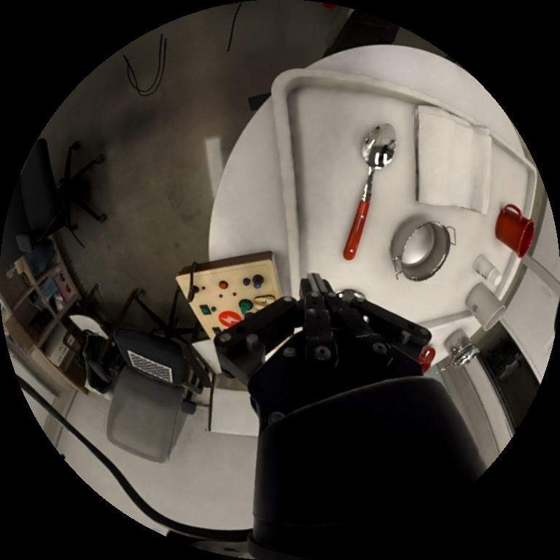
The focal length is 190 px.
Is the fingertip distance to the silver pot located at (430,238) shorter than 10 cm? Yes or no?
no

In 3D, how far are the fingertips from the white folded cloth located at (443,162)? Tell me briefly.
Around 24.9 cm to the white folded cloth located at (443,162).

how much further forward from the gripper tips to the red-handled utensil located at (383,154)
Tell me briefly.
Something like 7.8 cm.

If I want the jaws centered on the red-handled utensil located at (383,154) vertically in the wrist view, how far up or down do I go? Tell me briefly.
Should be 13.8 cm up.

